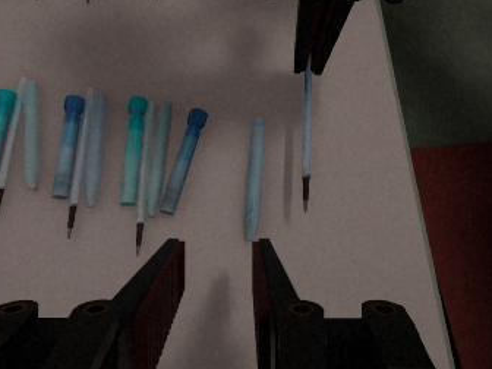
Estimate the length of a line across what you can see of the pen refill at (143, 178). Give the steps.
Actual size ~ 10.8 cm
Opposite edges: (137, 255), (151, 101)
Size in pixels = sqrt((151 - 137)**2 + (255 - 101)**2) = 155 px
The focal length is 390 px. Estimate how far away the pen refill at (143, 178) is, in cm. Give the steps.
Distance = focal length * actual size / size in pixels = 390 * 10.8 / 155 = 27.2 cm
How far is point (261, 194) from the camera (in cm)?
25.3
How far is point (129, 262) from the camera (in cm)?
24.3
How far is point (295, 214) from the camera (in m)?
0.254
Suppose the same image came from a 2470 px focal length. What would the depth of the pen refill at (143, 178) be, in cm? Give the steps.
Distance = focal length * actual size / size in pixels = 2470 * 10.8 / 155 = 172.1 cm
